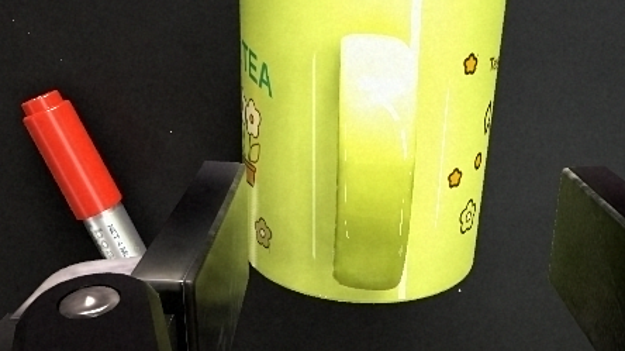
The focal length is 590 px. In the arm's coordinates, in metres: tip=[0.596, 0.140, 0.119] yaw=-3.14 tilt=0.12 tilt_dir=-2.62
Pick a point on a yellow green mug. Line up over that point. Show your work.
Yellow green mug: pixel (386, 110)
Where the gripper would land: (367, 168)
Offset right in the image ≈ 0.005 m
Offset up in the image ≈ 0.013 m
Image right, in the arm's axes = (cos(yaw), sin(yaw)) = (cos(-3.14), sin(-3.14)) = (-1.000, -0.002)
Image up, in the arm's axes = (-sin(yaw), cos(yaw)) = (0.002, -1.000)
Move = offset right · image right + offset up · image up = 0.005 · (-1.000, -0.002) + 0.013 · (0.002, -1.000) = (-0.005, -0.013) m
Target = tip + move = (0.596, 0.140) + (-0.005, -0.013) = (0.591, 0.127) m
Distance to move = √((-0.005)² + (-0.013)²) = 0.014 m
Already lined up (within 0.02 m)? 0.014 < 0.02, so yes
